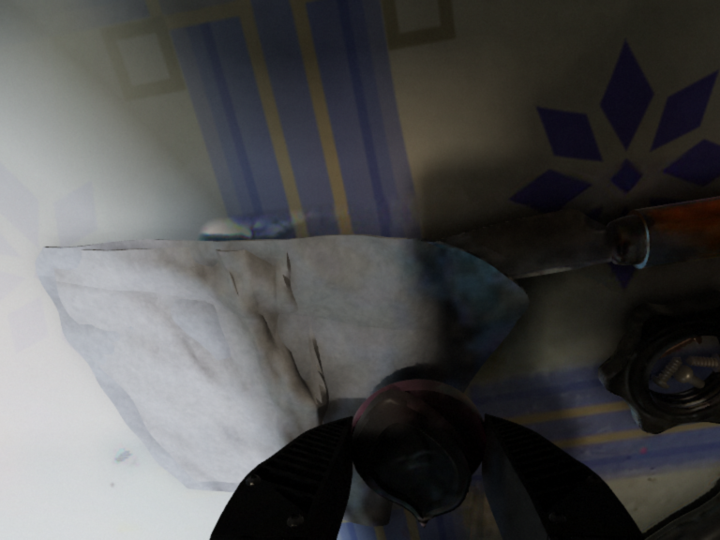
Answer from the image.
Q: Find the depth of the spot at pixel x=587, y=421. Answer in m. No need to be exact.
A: 0.20 meters
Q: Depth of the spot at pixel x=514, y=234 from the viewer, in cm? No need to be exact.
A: 16 centimeters
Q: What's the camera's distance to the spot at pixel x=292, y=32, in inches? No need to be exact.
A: 6 inches
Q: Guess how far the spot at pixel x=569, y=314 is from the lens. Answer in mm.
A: 179 millimeters
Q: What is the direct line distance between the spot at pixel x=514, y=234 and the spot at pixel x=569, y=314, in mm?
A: 51 millimeters
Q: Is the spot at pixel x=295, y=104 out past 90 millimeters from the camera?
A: yes
